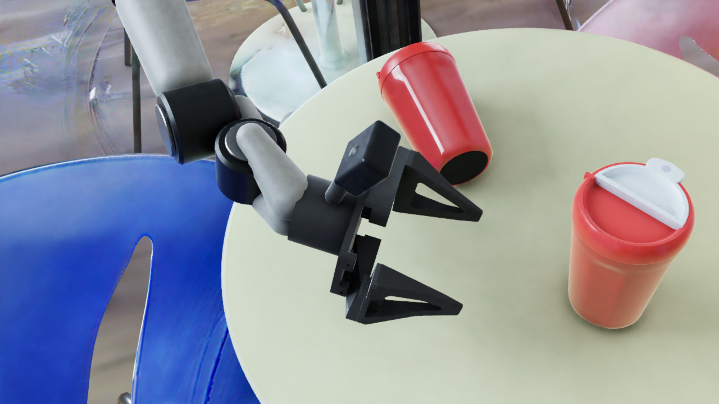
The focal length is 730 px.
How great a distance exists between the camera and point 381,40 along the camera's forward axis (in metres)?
1.252

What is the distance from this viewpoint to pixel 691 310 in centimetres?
63.4

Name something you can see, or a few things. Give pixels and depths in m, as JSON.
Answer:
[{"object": "red tumbler", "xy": [446, 130], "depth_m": 0.702}]

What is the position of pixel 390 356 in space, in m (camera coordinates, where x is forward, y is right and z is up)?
(0.638, 0.027, -0.136)

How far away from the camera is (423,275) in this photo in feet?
2.249

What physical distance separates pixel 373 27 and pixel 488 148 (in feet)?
1.849

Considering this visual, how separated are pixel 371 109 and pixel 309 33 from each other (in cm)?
119.7

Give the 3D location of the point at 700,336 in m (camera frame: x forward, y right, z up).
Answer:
(0.618, 0.289, -0.114)

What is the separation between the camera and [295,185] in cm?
56.7

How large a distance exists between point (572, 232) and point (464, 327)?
5.47 inches

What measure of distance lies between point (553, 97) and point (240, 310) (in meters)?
0.413

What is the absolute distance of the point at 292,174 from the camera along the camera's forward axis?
57.1 cm

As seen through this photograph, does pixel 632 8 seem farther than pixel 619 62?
Yes

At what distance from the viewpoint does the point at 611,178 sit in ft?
1.836

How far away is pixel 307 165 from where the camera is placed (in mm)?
788

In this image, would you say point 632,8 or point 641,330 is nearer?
point 641,330

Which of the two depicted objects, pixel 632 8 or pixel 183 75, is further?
pixel 632 8

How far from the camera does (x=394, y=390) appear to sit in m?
0.619
